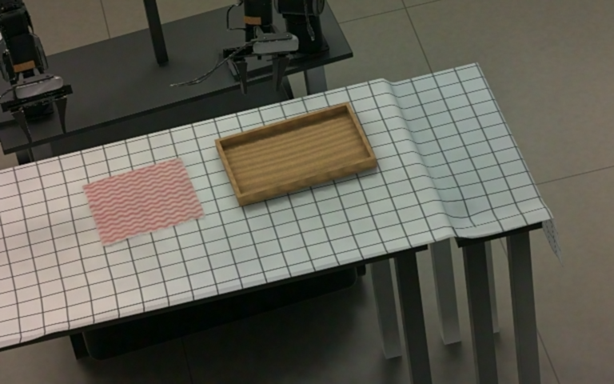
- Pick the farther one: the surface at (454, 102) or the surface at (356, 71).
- the surface at (356, 71)
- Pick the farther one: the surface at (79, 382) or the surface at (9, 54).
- the surface at (79, 382)
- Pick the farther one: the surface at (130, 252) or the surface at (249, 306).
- the surface at (249, 306)
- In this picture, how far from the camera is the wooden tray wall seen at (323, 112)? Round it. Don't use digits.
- four hundred sixty-three centimetres
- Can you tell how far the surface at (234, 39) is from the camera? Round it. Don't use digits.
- four hundred eighty-six centimetres
